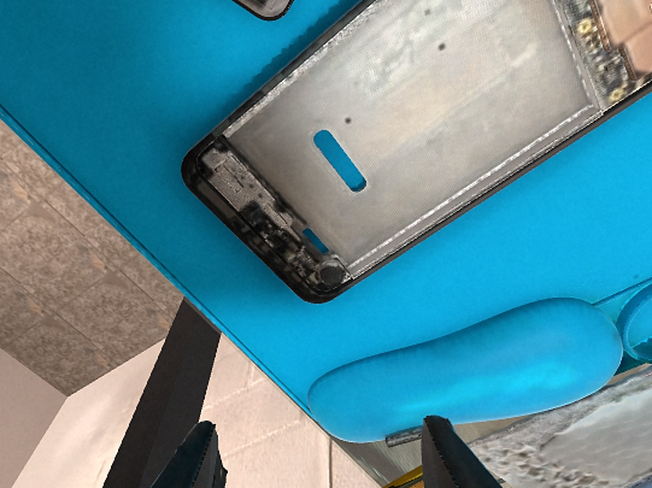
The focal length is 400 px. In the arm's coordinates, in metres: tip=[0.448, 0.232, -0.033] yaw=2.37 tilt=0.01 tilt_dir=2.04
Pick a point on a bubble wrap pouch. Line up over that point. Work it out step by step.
Bubble wrap pouch: at (616, 423)
Spot straight below the gripper: (312, 283)
Offset right in the image ≈ 0.134 m
Offset up in the image ≈ -0.083 m
Image right, in the arm's axes = (cos(yaw), sin(yaw)) = (cos(2.37), sin(2.37)) = (-0.717, 0.697)
Image up, in the arm's axes = (-sin(yaw), cos(yaw)) = (-0.697, -0.717)
Move = offset right × image right + offset up × image up = 0.134 × (-0.717, 0.697) + (-0.083) × (-0.697, -0.717) = (-0.038, 0.153) m
Target = tip + move = (0.448, 0.232) + (-0.038, 0.153) = (0.410, 0.385) m
Length of the move = √((-0.038)² + 0.153²) = 0.158 m
Lined up to begin with (within 0.02 m)? 0.158 ≥ 0.02, so no
